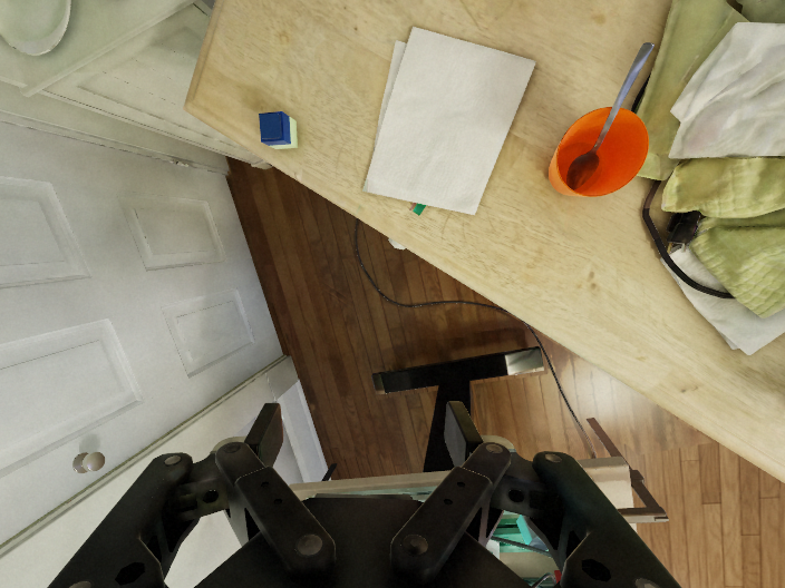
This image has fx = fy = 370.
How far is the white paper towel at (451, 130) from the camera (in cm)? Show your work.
True size ≈ 15.4 cm
Edges: (380, 111), (502, 145)
Size in the image = √((502 - 380)² + (145 - 111)²) = 127 px
Distance = focal length × true size / size in the image = 370 × 15.4 / 127 = 44.9 cm
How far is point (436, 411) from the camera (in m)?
1.154
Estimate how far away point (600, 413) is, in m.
1.380
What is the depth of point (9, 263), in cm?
73.2
